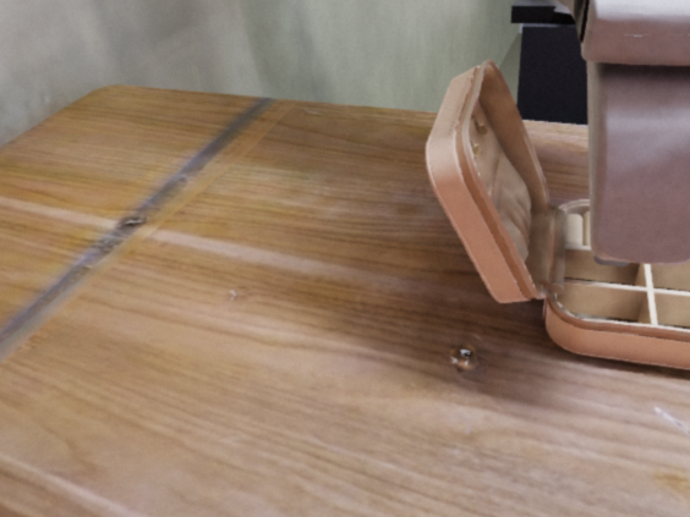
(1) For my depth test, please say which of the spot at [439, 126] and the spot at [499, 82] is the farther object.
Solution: The spot at [499, 82]
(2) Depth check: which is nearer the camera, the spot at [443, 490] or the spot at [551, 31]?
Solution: The spot at [443, 490]
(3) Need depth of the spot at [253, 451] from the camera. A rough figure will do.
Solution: Around 27 cm
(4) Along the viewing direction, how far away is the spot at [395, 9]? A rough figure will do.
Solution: Around 137 cm
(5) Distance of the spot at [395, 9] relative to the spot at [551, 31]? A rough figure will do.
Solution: Around 84 cm
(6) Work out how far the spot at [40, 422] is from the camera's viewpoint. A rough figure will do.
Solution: Around 30 cm
